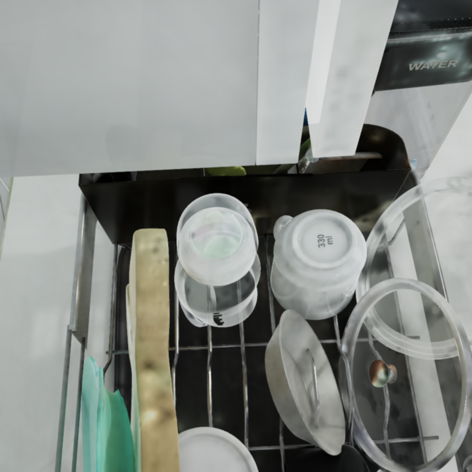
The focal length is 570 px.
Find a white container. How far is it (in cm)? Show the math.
Pixel: (320, 253)
Edges: (272, 261), (363, 267)
Size in the image = √((363 - 272)² + (267 - 261)²) = 91 px
Real size ≈ 7.7 cm
Depth = focal length × real size / size in the image = 570 × 7.7 / 91 = 48.2 cm
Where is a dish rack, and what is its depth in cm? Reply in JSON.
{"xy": [85, 213], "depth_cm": 52.2}
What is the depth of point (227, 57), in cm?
19.7
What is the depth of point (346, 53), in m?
0.20
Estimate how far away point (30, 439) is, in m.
0.56
